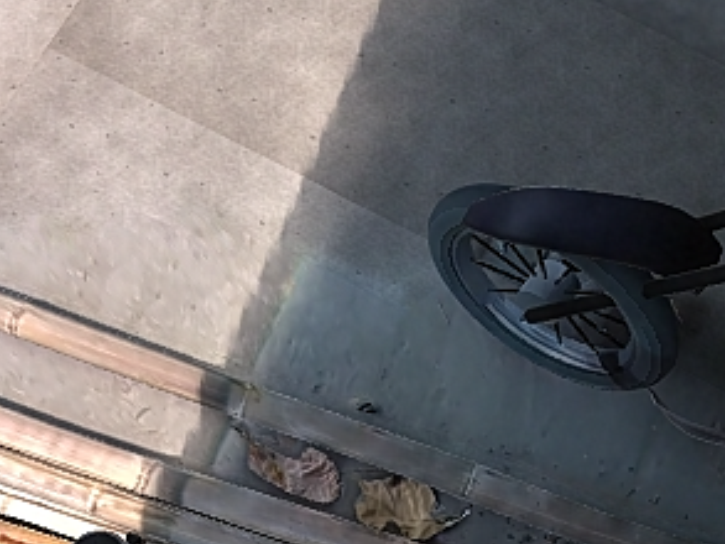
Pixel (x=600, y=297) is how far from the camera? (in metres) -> Approx. 2.00 metres
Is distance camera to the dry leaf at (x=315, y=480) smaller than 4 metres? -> Yes
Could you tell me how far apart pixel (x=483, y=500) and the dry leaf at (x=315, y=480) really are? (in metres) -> Approx. 0.33 metres
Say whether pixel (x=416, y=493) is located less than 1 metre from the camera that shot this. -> No
